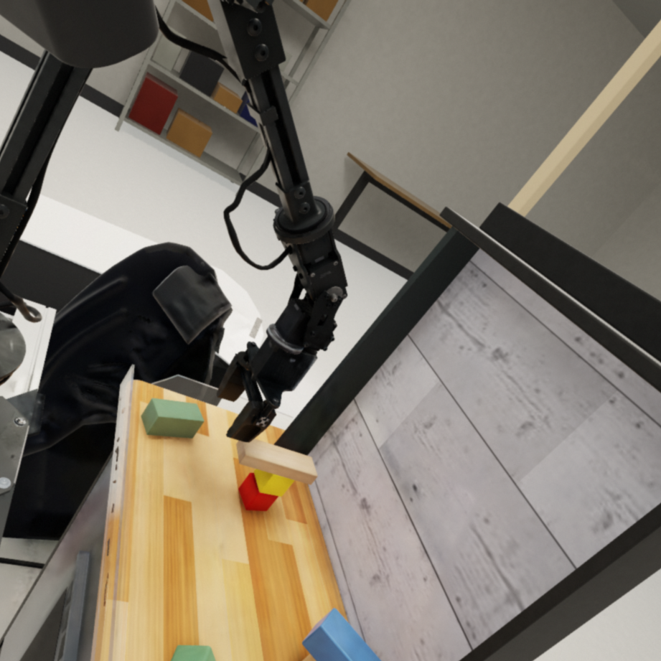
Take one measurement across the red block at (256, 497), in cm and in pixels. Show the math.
Actual size ≈ 4.0 cm
Edges: (241, 483), (268, 508)
Apparent size = √((268 - 241)² + (508 - 483)²) = 37 px
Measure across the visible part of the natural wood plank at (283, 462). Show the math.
Actual size ≈ 9.2 cm
Edges: (236, 448), (316, 472)
Apparent size = √((316 - 236)² + (472 - 448)²) = 84 px
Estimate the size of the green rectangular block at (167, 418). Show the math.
Actual size ≈ 7.0 cm
Edges: (141, 415), (203, 422)
Apparent size = √((203 - 141)² + (422 - 415)²) = 62 px
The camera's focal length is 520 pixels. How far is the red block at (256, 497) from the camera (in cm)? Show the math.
Depth = focal length × actual size / apparent size = 520 × 4.0 / 37 = 56.2 cm
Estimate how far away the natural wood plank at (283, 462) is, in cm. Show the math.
Depth = focal length × actual size / apparent size = 520 × 9.2 / 84 = 57.0 cm
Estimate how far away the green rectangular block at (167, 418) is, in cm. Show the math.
Depth = focal length × actual size / apparent size = 520 × 7.0 / 62 = 58.7 cm
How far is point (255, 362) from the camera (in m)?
0.507
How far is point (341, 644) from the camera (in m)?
0.411
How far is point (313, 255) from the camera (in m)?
0.427
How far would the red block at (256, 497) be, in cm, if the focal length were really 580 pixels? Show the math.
Depth = focal length × actual size / apparent size = 580 × 4.0 / 37 = 62.7 cm
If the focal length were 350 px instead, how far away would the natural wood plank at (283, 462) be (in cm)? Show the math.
Depth = focal length × actual size / apparent size = 350 × 9.2 / 84 = 38.3 cm
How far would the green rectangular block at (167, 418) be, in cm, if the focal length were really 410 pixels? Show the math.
Depth = focal length × actual size / apparent size = 410 × 7.0 / 62 = 46.3 cm
